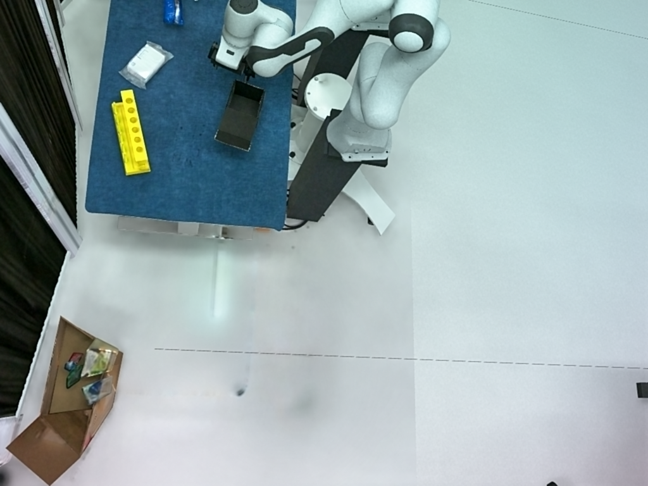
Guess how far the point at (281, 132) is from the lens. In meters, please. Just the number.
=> 2.05
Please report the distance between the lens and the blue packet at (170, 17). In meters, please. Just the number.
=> 2.03
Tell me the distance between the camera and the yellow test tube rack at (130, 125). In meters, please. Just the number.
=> 1.85
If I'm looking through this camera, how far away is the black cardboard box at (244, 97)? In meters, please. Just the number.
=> 2.05
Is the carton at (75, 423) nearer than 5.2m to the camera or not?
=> Yes
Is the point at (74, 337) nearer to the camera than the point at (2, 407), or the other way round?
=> point at (2, 407)
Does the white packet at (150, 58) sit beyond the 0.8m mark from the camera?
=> Yes
